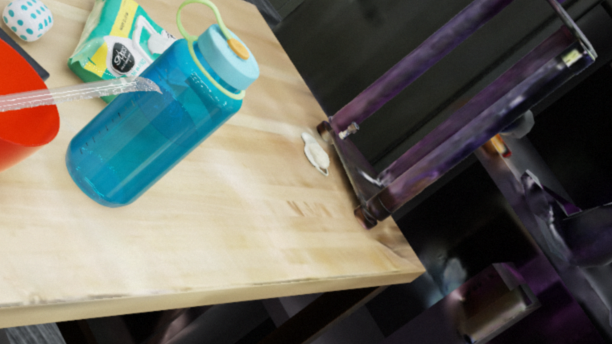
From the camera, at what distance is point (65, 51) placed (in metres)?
1.140

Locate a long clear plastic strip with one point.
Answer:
[34, 96]

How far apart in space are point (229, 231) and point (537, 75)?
54.2 centimetres

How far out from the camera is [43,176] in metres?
0.944

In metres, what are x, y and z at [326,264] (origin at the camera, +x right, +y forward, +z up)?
(0.028, 1.333, -0.128)

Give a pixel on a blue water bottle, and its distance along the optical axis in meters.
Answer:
(129, 141), 0.942 meters

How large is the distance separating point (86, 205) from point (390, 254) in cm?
68.9

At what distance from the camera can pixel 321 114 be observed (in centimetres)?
172.8

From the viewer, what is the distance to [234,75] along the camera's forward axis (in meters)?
0.918

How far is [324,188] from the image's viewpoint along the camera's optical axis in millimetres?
1513

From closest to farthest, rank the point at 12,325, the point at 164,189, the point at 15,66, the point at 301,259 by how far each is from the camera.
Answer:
the point at 12,325 < the point at 15,66 < the point at 164,189 < the point at 301,259

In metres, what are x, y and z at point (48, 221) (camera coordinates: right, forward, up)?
(-0.241, 0.905, -0.047)

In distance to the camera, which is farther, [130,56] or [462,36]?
[462,36]

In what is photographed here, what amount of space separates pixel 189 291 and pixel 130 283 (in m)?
0.092

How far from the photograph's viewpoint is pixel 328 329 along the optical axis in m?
1.690

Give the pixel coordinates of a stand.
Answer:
[527,83]

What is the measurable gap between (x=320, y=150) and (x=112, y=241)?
0.623 m

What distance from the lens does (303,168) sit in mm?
1493

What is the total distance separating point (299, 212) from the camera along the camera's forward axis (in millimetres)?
1374

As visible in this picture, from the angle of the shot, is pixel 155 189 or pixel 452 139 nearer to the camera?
pixel 155 189
